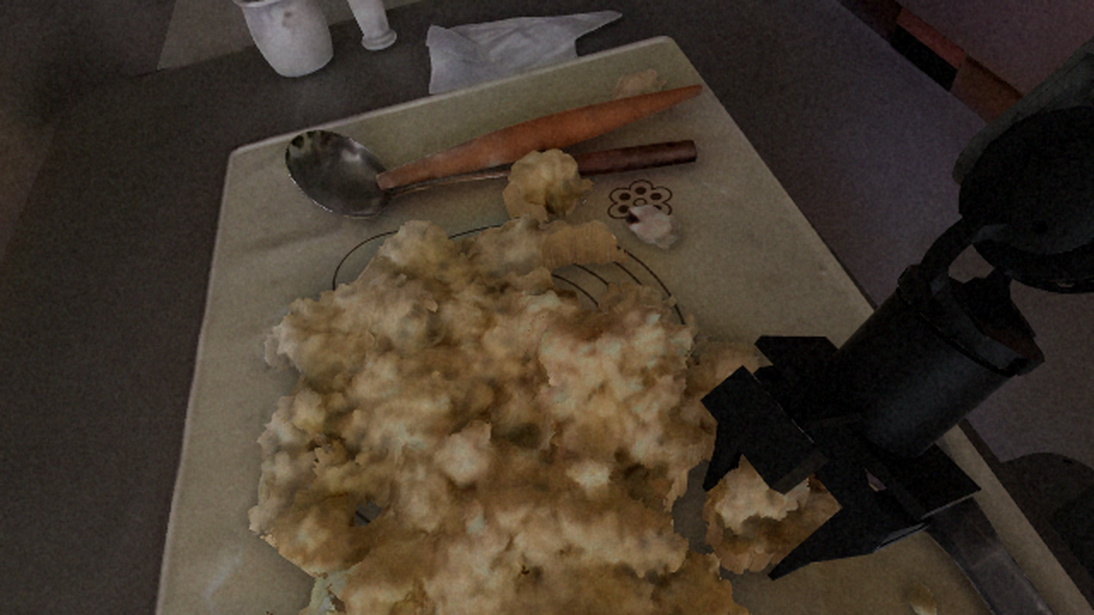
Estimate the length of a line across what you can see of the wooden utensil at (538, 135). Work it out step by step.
Physical size: about 31.7 cm
Endpoints: (377, 181), (702, 89)
Size in the image = sqrt((702 - 377)^2 + (181 - 89)^2) = 338 px
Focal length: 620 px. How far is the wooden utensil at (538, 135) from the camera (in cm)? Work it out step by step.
Distance from the camera = focal length * physical size / size in the image = 620 * 31.7 / 338 = 58.1 cm
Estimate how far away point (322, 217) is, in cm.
58.9
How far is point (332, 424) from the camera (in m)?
0.429
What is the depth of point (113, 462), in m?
0.454
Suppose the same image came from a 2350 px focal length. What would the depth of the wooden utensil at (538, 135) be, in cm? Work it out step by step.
Distance from the camera = focal length * physical size / size in the image = 2350 * 31.7 / 338 = 220.4 cm
